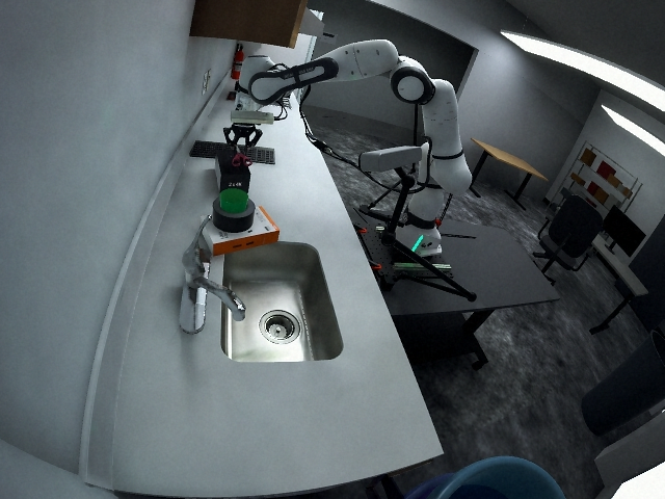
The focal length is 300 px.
> Compute the depth of the faucet seen at (x=233, y=301) in camera coordinates. Roughly is fine.
0.47 metres or so.
> Estimate how far from the lens the tap seen at (x=190, y=318) is. Roughly is fine.
Somewhere near 0.57 metres.
> how far the green cup seen at (x=239, y=200) from the tap seen at (x=190, y=318)
Roughly is fine.
The distance is about 0.37 metres.
> What depth does the camera see point (x=170, y=110) at? Roughly is fine.
Looks like 0.74 metres.
